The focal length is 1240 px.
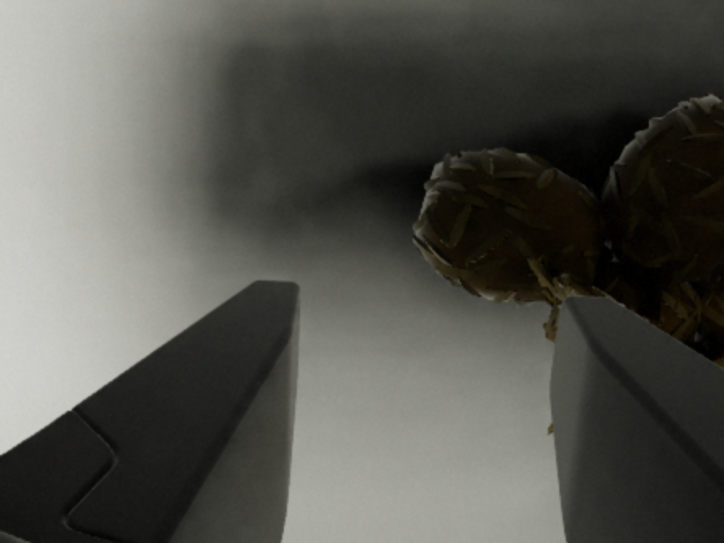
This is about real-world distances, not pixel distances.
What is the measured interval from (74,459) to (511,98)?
0.419 ft

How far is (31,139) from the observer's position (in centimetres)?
18.4

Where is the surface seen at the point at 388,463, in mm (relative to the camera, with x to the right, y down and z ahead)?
(4, 31, 200)

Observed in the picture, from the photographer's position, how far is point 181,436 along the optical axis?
0.246 feet

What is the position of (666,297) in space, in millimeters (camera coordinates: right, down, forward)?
(43, 4, 178)

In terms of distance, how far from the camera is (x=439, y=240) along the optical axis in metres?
0.175

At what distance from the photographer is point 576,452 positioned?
10.1 cm

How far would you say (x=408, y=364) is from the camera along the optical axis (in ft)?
0.643

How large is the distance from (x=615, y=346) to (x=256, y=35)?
10.2 centimetres

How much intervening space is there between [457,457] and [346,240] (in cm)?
4.0

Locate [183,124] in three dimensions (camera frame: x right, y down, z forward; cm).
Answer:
(-2.7, -2.2, 18.5)

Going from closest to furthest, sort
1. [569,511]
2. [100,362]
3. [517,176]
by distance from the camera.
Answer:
[569,511] → [517,176] → [100,362]

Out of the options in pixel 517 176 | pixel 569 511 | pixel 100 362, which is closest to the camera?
pixel 569 511

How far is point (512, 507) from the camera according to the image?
0.203 metres

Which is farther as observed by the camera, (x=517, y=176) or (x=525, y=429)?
(x=525, y=429)

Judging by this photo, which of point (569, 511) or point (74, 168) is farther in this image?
point (74, 168)

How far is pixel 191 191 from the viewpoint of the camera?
18.8 cm

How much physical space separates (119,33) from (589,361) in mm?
108

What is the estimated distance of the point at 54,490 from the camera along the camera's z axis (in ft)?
0.220

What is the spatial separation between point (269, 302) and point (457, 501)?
108mm

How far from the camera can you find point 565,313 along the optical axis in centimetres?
10.8

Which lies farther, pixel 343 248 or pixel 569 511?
pixel 343 248

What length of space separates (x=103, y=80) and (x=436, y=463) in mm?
79
